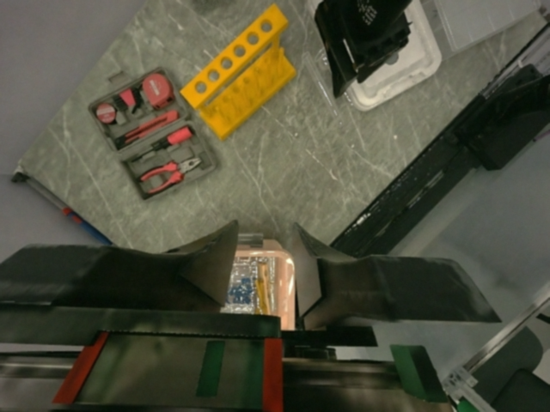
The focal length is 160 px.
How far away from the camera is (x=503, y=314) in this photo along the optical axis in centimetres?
45.0

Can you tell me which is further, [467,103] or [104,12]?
[467,103]

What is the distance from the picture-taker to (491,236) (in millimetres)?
423

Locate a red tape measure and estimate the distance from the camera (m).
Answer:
[157,92], 0.351 m

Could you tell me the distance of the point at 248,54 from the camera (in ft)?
0.95

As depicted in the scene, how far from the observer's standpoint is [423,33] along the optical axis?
361 millimetres

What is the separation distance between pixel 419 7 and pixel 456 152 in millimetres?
336

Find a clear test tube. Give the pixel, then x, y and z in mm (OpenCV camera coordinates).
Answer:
[324, 91], at (113, -262, 366)

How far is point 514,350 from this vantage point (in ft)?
2.47

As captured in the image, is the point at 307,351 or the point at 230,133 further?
the point at 230,133

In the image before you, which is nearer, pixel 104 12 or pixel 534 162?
pixel 104 12

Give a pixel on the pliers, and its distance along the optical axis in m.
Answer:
[183,166], 0.375 m

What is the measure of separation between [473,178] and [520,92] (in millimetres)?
179

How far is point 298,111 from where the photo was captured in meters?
0.39

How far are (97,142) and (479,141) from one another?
2.960 ft

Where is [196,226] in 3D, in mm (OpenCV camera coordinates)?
(-200, 51, 408)

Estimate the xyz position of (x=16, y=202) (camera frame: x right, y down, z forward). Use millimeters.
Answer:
(-582, -9, 361)

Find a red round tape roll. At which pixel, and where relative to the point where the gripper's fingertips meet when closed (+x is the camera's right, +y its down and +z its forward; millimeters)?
(104, 112), offset (-379, -226, 219)

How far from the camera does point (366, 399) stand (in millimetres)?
26

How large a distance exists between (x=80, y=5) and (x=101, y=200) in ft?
1.25

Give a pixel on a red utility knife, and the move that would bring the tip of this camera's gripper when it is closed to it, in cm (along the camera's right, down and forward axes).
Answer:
(119, 141), offset (-34.8, -16.2, 22.4)

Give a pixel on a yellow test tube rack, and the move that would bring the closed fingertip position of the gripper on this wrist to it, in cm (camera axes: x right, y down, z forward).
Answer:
(226, 120), offset (-9.8, -20.0, 20.7)

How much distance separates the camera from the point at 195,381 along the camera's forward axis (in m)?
0.02
